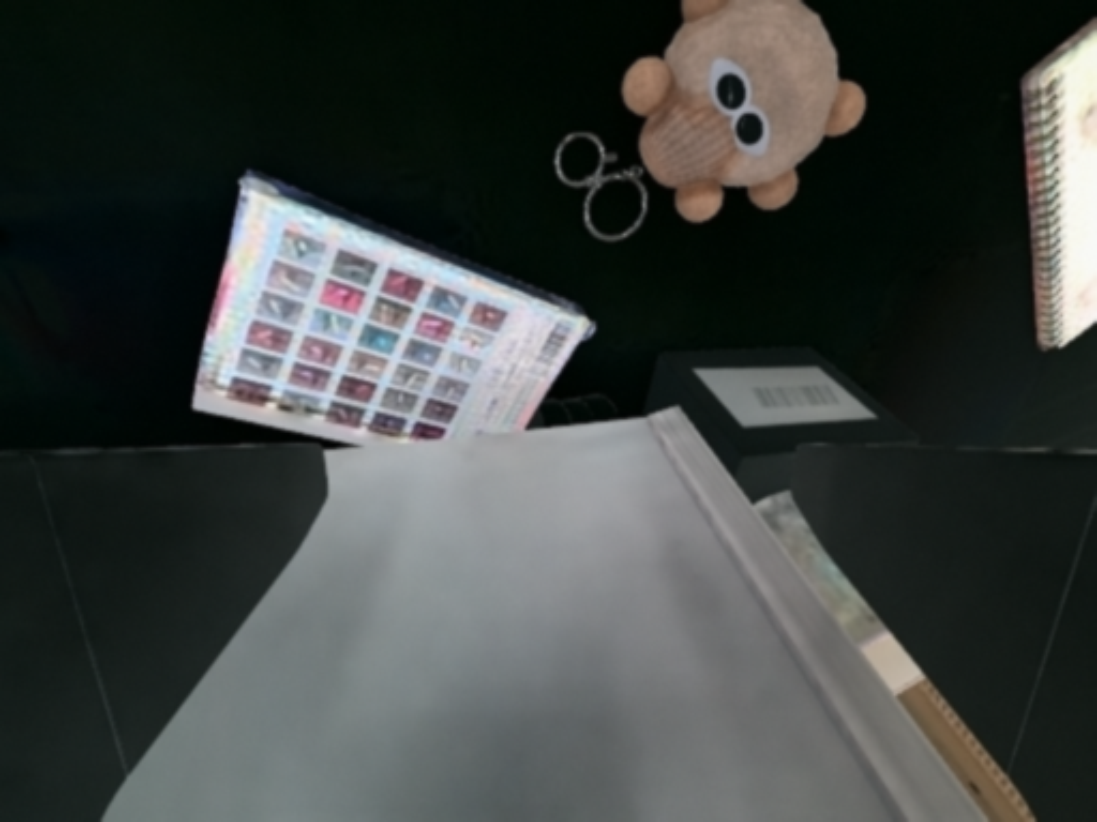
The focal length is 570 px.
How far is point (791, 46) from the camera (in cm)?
18.4
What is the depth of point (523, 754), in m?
0.14
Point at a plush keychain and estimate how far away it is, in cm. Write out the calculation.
Position in the image: (772, 88)
Opposite edges: (668, 45), (801, 160)
Size in the image = √((801 − 668)² + (160 − 45)²) = 176 px
True size ≈ 6.3 cm
Distance = focal length × true size ÷ size in the image = 570 × 6.3 ÷ 176 = 20.4 cm
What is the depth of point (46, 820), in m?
0.05
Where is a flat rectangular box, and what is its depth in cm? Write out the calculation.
Position in the image: (403, 326)
Opposite edges: (218, 288), (563, 365)
Size in the image = √((563 − 218)² + (365 − 288)²) = 353 px
True size ≈ 14.6 cm
Distance = focal length × true size ÷ size in the image = 570 × 14.6 ÷ 353 = 23.6 cm
